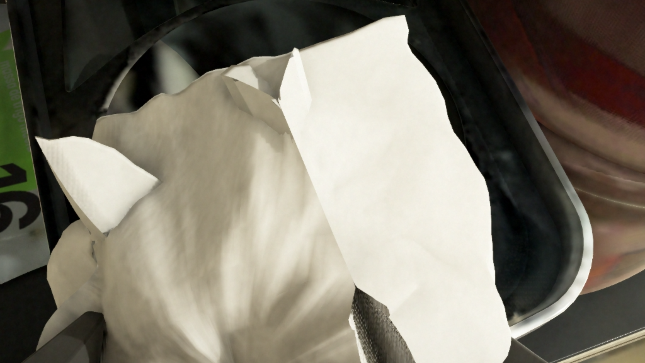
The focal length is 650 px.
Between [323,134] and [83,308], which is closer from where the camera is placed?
[323,134]

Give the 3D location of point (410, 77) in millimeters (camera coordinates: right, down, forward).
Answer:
(13, -16, 98)

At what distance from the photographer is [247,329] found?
0.073 metres

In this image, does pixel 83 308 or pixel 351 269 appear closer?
pixel 351 269

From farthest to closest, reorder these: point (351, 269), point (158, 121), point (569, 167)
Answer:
point (569, 167)
point (158, 121)
point (351, 269)

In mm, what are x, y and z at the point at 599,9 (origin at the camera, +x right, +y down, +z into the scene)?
(91, -56, 212)

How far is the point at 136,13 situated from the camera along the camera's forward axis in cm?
28.7

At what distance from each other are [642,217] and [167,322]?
272mm

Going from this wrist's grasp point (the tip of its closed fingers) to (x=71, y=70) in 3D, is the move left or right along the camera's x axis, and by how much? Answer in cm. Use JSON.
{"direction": "left", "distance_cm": 7.3}

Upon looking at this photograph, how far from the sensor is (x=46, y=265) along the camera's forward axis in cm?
42.7

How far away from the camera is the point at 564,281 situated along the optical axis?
0.174 meters

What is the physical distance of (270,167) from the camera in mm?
77

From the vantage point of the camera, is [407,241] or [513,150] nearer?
[407,241]

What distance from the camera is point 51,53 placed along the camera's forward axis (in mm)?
206

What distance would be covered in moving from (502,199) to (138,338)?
0.134 meters

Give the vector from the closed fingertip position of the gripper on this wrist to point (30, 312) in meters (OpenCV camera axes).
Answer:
(-0.178, 0.059, 0.298)

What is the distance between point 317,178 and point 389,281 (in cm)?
1.5

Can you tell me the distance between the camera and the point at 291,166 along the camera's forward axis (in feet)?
0.246

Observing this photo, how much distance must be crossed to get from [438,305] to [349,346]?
0.011 meters

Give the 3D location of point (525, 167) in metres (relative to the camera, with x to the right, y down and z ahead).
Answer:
(0.061, -0.004, 0.196)

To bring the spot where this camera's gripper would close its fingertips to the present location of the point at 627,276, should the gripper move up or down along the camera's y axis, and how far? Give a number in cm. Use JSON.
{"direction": "down", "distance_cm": 3.1}

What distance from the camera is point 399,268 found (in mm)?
71

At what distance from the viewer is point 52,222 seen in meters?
0.168

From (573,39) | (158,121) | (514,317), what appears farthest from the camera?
(573,39)

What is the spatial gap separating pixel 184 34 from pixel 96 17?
71mm

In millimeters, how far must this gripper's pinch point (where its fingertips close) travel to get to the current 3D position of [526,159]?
111
